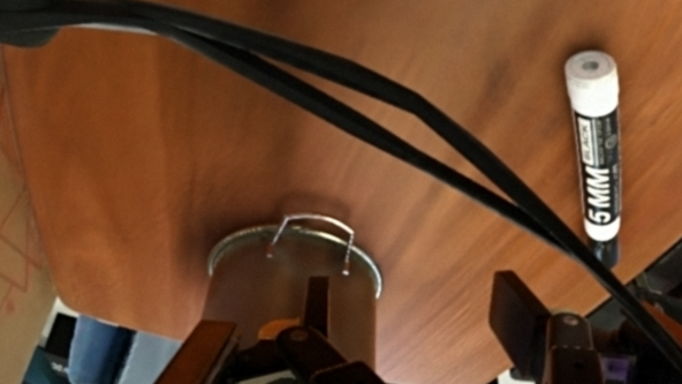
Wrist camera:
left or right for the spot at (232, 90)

left

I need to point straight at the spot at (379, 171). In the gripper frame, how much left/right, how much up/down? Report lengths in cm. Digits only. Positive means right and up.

(-0.7, 3.5)

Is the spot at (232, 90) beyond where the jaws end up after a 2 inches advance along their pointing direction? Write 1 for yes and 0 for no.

0

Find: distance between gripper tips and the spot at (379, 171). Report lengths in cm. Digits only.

5.6

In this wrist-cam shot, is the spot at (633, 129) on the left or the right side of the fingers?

right

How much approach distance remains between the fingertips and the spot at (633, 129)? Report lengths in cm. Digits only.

1.8

